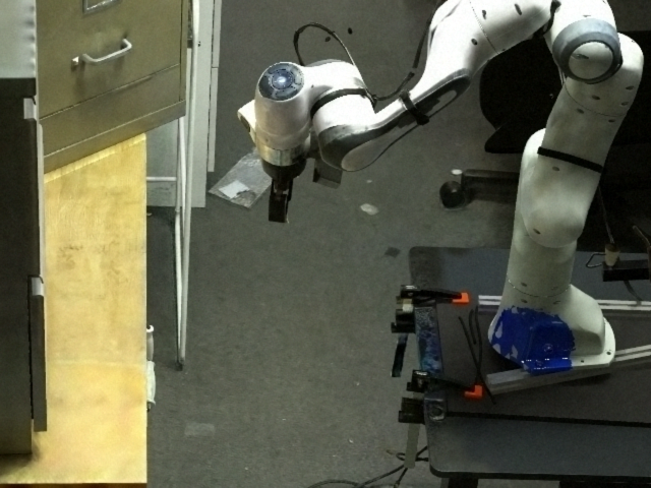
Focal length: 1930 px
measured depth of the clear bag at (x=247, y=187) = 16.4 ft
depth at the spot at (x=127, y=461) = 9.6 ft
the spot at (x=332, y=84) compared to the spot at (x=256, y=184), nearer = the spot at (x=332, y=84)
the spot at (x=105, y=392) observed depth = 10.0 ft
